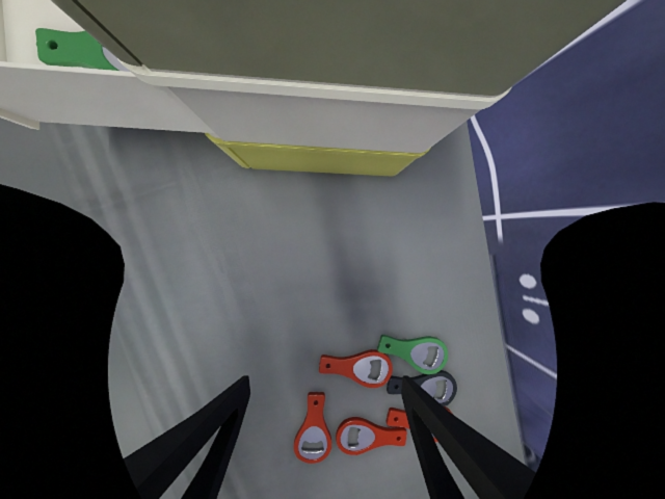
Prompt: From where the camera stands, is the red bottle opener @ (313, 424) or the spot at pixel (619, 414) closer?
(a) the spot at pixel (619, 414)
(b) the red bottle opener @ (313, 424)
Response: (a)

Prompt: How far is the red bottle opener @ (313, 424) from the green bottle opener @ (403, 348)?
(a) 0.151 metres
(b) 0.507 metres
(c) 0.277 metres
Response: (a)

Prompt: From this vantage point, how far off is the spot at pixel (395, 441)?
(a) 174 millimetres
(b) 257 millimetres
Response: (b)

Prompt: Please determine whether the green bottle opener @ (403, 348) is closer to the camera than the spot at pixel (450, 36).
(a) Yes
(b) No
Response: (b)

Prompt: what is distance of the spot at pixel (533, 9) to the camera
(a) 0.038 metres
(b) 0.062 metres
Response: (b)

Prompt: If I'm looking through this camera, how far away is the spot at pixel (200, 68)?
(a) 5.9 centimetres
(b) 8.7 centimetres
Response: (b)

